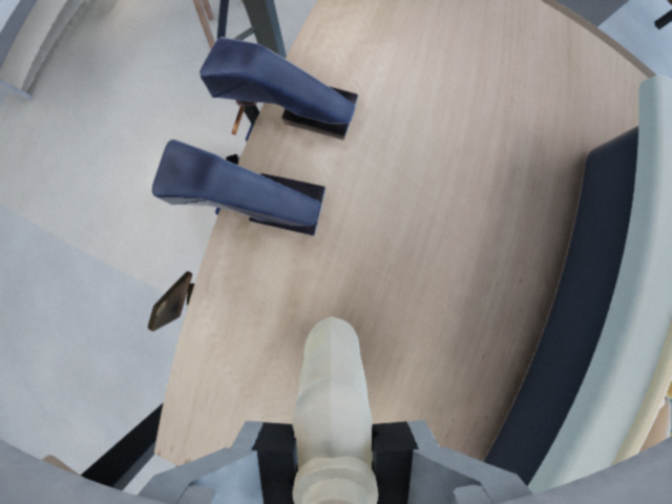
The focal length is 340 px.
viewer distance to the spot at pixel (544, 488) (mm): 86
depth at the blue clamp near (275, 75) (mm): 127
larger camera distance the spot at pixel (268, 195) or the white cleaner bottle near (327, 371): spot at pixel (268, 195)
the spot at pixel (563, 445)/the spot at pixel (227, 64) closer to camera: spot at pixel (563, 445)
Euclidean the white cleaner bottle near (327, 371)–the blue clamp near (275, 75) (mm): 115
farther from camera (the spot at pixel (320, 360) vs the spot at pixel (520, 401)): spot at pixel (520, 401)
